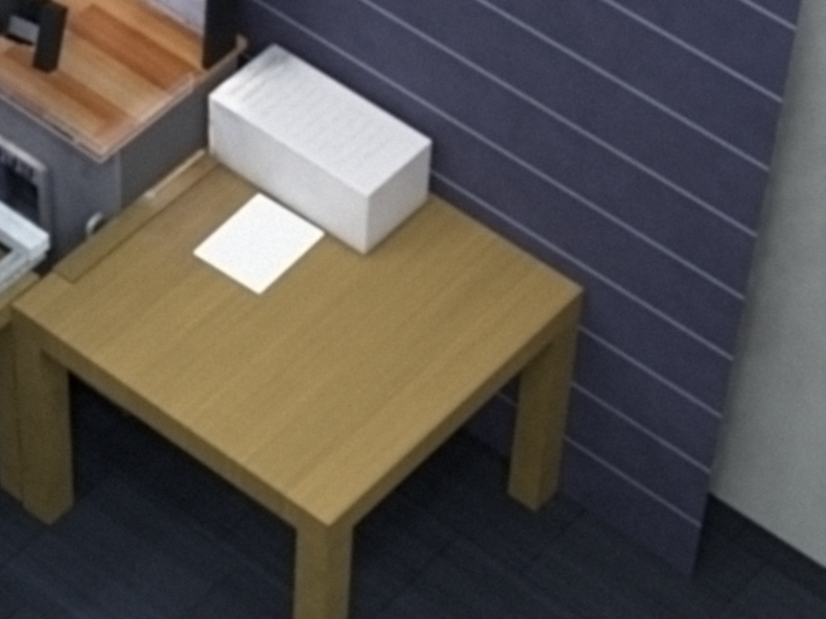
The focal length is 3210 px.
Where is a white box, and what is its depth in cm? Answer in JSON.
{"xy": [272, 103], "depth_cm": 437.3}
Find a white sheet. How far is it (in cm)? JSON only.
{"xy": [258, 251], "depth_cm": 434.9}
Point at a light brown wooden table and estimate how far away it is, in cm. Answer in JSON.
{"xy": [93, 245], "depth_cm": 434.3}
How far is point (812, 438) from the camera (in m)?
4.41
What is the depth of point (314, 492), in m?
4.07
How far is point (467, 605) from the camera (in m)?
4.50
